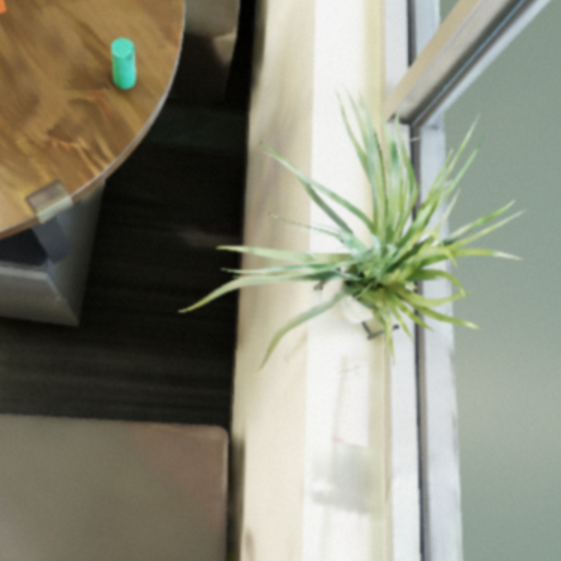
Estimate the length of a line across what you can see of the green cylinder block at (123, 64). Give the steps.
Actual size ≈ 6.3 cm
Edges: (123, 39), (123, 88)
Apparent size = 88 − 39 = 49 px
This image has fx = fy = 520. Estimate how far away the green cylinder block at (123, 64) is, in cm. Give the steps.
Depth = focal length × actual size ÷ apparent size = 520 × 6.3 ÷ 49 = 66.9 cm
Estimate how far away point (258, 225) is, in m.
1.448
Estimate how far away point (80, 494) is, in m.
1.187
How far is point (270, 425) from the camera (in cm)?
108.5
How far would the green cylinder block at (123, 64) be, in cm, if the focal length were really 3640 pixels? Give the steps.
Depth = focal length × actual size ÷ apparent size = 3640 × 6.3 ÷ 49 = 468.0 cm
